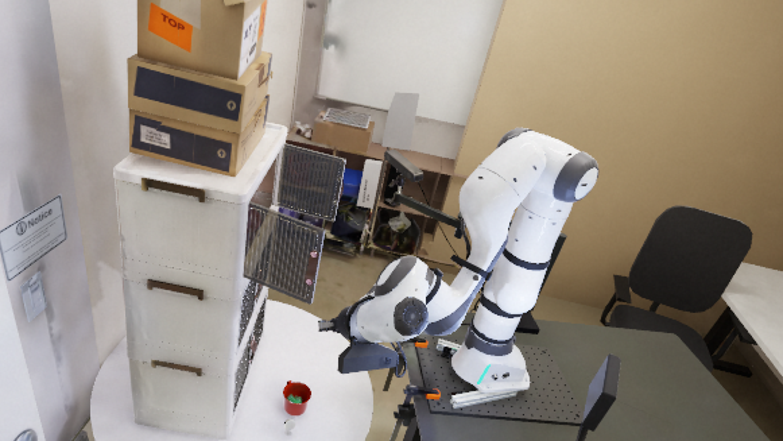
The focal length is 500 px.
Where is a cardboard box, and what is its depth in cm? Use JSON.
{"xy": [198, 4], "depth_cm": 96.5}
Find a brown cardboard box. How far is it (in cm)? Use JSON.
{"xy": [178, 92], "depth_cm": 104.1}
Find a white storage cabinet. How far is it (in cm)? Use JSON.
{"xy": [179, 309], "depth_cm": 123.7}
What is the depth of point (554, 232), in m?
1.151
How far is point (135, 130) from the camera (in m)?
1.101
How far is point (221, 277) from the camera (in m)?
1.171
